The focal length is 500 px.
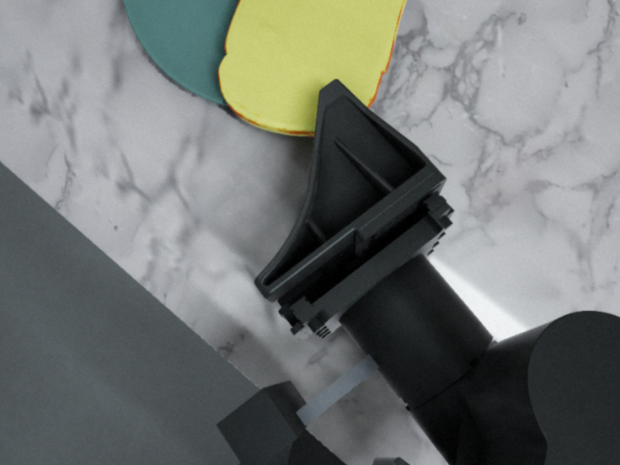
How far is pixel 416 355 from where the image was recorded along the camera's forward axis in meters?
0.228

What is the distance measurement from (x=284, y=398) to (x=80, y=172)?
21.1 cm

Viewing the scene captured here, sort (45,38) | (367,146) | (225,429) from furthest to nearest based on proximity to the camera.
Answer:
1. (45,38)
2. (367,146)
3. (225,429)

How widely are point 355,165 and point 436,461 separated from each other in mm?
207

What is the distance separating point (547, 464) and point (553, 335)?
0.132 ft

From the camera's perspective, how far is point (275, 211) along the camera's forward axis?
0.331m

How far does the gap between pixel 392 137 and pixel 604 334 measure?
0.127 metres

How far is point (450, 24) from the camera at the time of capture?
325 millimetres

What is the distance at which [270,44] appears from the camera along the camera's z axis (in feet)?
0.988

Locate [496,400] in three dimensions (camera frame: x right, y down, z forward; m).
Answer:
(0.067, 0.060, 0.176)

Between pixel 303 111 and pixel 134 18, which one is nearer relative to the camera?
pixel 303 111

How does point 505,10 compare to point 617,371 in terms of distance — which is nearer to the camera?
point 617,371

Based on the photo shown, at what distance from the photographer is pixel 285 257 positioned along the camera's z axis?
228 mm

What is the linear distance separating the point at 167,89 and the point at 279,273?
0.172 m

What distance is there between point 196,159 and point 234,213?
0.146ft

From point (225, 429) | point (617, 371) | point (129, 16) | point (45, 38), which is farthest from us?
point (45, 38)

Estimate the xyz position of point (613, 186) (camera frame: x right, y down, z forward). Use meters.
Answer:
(0.196, -0.030, 0.319)

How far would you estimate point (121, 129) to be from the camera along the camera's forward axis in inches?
13.25

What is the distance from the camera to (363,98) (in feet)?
0.942

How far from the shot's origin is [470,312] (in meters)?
0.244

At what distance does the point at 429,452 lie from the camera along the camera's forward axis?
1.066 feet

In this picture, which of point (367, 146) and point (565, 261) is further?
point (565, 261)

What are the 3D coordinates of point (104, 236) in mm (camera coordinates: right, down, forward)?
(-140, 3, 337)
